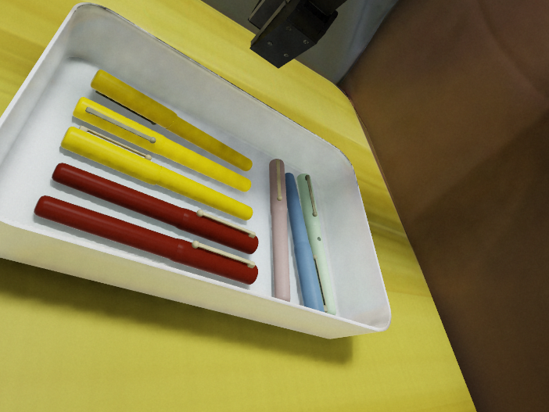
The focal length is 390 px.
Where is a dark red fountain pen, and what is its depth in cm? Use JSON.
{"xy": [53, 210], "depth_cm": 20.3}
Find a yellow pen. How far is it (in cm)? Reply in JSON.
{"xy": [239, 161], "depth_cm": 33.3}
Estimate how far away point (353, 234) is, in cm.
34.5
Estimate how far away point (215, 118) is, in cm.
34.8
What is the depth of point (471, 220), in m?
0.454
